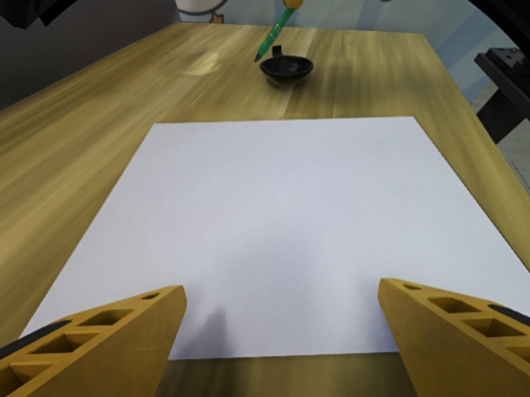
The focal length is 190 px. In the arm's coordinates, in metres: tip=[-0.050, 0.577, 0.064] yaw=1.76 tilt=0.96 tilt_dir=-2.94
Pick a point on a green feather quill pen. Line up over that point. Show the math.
Green feather quill pen: pixel (278, 28)
Spot straight below the gripper: (282, 298)
Gap right in the image ≈ 0.003 m
Gap up in the image ≈ 0.242 m
Image right, in the arm's axes = (cos(yaw), sin(yaw)) = (cos(1.76), sin(1.76)) = (-0.188, 0.982)
Image up, in the arm's axes = (-sin(yaw), cos(yaw)) = (-0.982, -0.188)
Move = gap right * image right + gap up * image up = 0.003 * (-0.188, 0.982) + 0.242 * (-0.982, -0.188) = (-0.238, -0.043) m
Target = tip + move = (-0.050, 0.577) + (-0.238, -0.043) = (-0.288, 0.534) m
Length of the move = sqrt((-0.238)^2 + (-0.043)^2) = 0.242 m
Already lined up (within 0.02 m)? 0.242 >= 0.02, so no
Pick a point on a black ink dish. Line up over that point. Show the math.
Black ink dish: pixel (274, 69)
Spot straight below the gripper: (282, 298)
Gap right in the image ≈ -0.005 m
Gap up in the image ≈ 0.315 m
Image right, in the arm's axes = (cos(yaw), sin(yaw)) = (cos(1.76), sin(1.76)) = (-0.188, 0.982)
Image up, in the arm's axes = (-sin(yaw), cos(yaw)) = (-0.982, -0.188)
Move = gap right * image right + gap up * image up = -0.005 * (-0.188, 0.982) + 0.315 * (-0.982, -0.188) = (-0.308, -0.064) m
Target = tip + move = (-0.050, 0.577) + (-0.308, -0.064) = (-0.358, 0.513) m
Length of the move = sqrt((-0.308)^2 + (-0.064)^2) = 0.315 m
Already lined up (within 0.02 m)? 0.315 >= 0.02, so no
